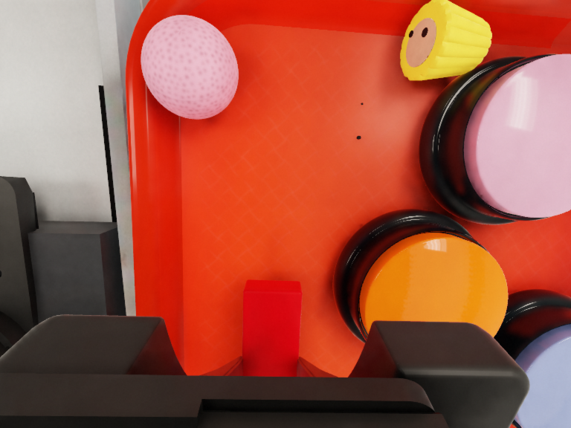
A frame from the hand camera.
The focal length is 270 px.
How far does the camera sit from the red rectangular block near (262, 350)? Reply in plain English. The estimated depth of the red rectangular block near (262, 350) from the camera is 5.3 inches.
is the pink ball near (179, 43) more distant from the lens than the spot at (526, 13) no
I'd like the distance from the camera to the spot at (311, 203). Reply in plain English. From where the picture was taken, the spot at (311, 203) is about 6.1 inches away.
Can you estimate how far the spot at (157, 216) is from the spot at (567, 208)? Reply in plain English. The spot at (567, 208) and the spot at (157, 216) sit about 7.8 inches from each other.
